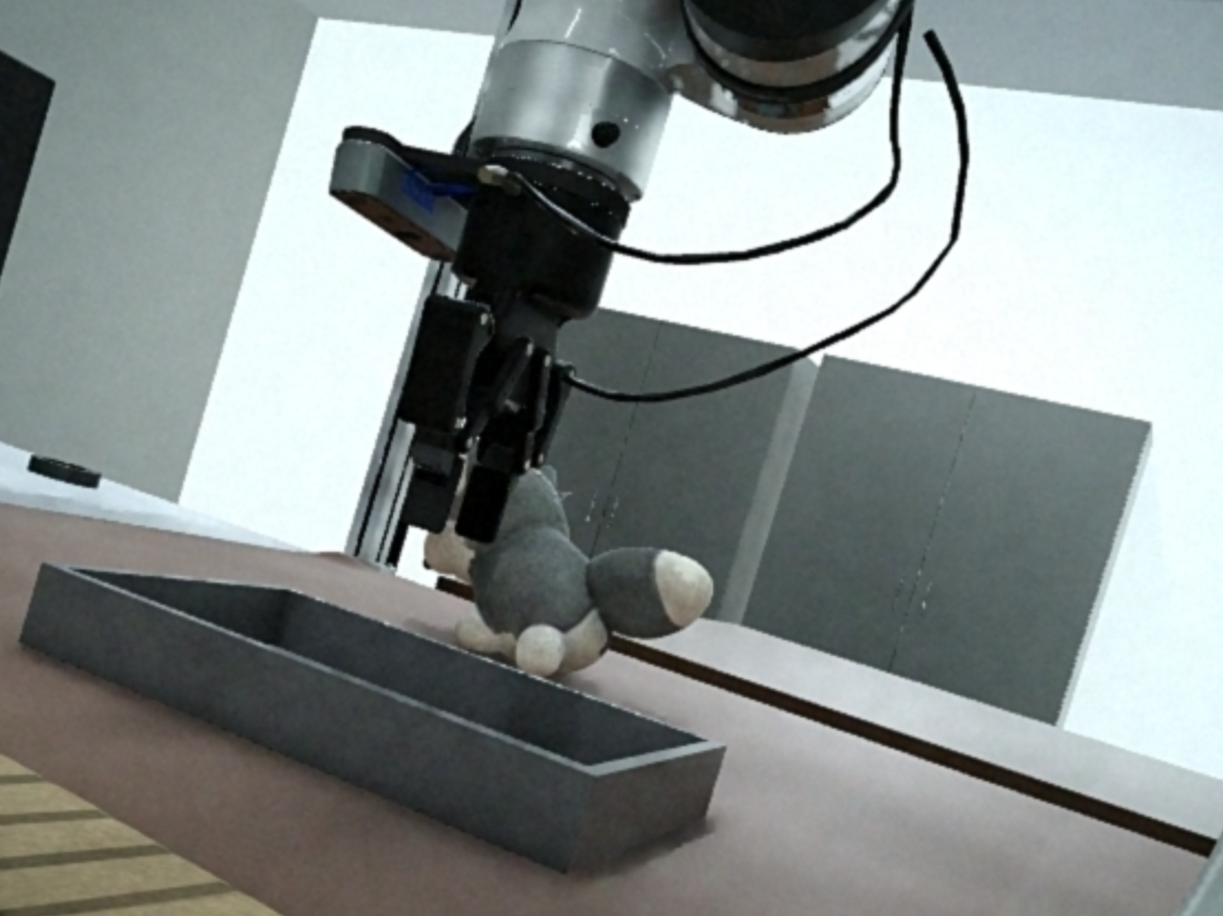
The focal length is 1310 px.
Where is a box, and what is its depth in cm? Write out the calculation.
Location: (195, 634)
Edges: (33, 589), (686, 824)
Apparent size = √((686 - 33)² + (824 - 589)²) = 694 px
Physical size ≈ 31.9 cm
Depth = focal length · physical size / apparent size = 1310 · 31.9 / 694 = 60.2 cm
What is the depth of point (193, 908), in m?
0.326
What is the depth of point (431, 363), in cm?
58.3
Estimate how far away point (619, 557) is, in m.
1.031
